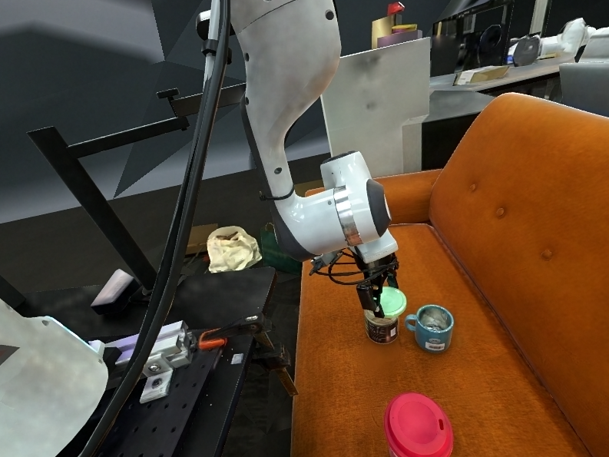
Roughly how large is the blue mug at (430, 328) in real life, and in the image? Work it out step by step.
True span ≈ 10.7 cm
Edges: (416, 340), (451, 314)
Apparent span = √((451 - 416)² + (340 - 314)²) = 44 px
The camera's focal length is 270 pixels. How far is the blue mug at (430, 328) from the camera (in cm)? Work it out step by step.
Distance from the camera = focal length × true span / apparent span = 270 × 10.7 / 44 = 65.7 cm
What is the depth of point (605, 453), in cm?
42.1
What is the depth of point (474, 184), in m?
0.876
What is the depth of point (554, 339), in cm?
52.8
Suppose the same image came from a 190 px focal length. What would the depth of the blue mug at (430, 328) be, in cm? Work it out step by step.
Distance from the camera = focal length × true span / apparent span = 190 × 10.7 / 44 = 46.2 cm
